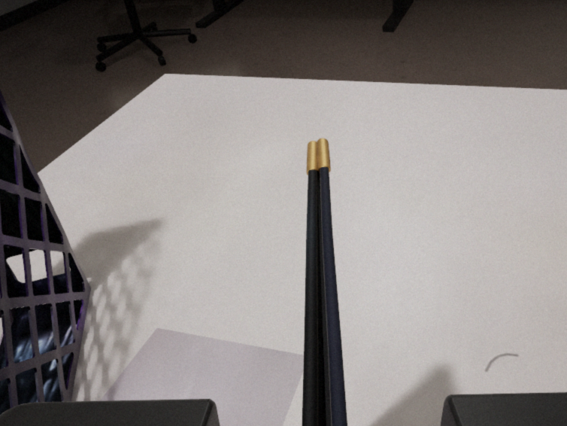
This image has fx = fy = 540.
Find out if point (280,287) is farther than 37 cm from the camera
(yes/no) -> Yes.
Need depth of point (242,329) from the camera. [cm] -> 50.7 cm.
From point (242,329), how far is point (463,200) (cm)? -> 28.9 cm.
